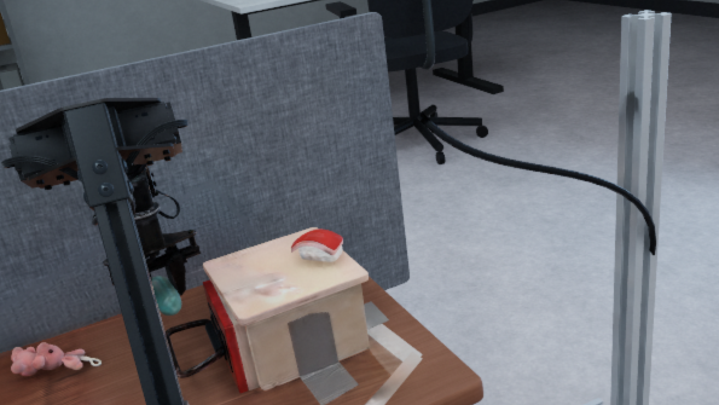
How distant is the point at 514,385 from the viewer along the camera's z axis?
1.789 meters

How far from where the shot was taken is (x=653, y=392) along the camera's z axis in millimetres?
1704

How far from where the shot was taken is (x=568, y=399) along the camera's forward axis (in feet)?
5.634

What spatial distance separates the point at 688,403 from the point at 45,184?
1.610 m

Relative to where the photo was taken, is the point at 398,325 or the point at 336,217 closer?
the point at 398,325

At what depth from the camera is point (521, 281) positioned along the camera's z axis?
2.227 m

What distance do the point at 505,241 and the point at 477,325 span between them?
1.692 feet

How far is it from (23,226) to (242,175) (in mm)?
289

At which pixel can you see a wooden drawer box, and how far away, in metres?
(331, 319), 0.804 metres

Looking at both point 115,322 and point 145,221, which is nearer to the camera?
point 145,221

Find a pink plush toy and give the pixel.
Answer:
[32,362]

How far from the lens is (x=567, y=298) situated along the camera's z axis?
2111 millimetres

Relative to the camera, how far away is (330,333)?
809mm

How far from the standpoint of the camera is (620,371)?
53.5 centimetres

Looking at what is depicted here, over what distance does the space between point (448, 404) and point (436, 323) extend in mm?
1340

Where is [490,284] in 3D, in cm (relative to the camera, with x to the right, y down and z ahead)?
(40.9, 25.8, 223.0)

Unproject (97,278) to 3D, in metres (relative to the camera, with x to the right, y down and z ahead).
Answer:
(-0.355, 0.103, 0.963)

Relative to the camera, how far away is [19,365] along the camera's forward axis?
2.816ft

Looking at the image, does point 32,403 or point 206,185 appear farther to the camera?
point 206,185
